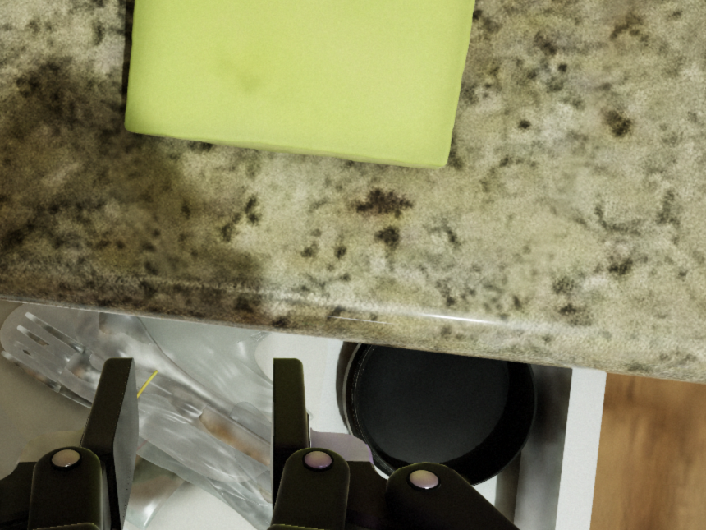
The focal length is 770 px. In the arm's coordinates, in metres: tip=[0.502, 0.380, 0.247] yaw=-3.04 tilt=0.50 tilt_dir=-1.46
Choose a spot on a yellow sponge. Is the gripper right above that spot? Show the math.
Yellow sponge: at (382, 62)
Where the gripper would land: (228, 371)
Offset right in the image ≈ 0.055 m
Offset up in the image ≈ 0.107 m
Image right, in the arm's axes = (cos(yaw), sin(yaw)) = (cos(-3.04), sin(-3.04)) = (-0.995, -0.101)
Image up, in the arm's axes = (-sin(yaw), cos(yaw)) = (0.101, -0.995)
Move = offset right · image right + offset up · image up = 0.055 · (-0.995, -0.101) + 0.107 · (0.101, -0.995) = (-0.044, -0.112) m
Target = tip + move = (0.502, 0.380) + (-0.044, -0.112) = (0.458, 0.268) m
Distance to move = √((-0.044)² + (-0.112)²) = 0.120 m
Lined up (within 0.02 m)? 0.120 ≥ 0.02, so no
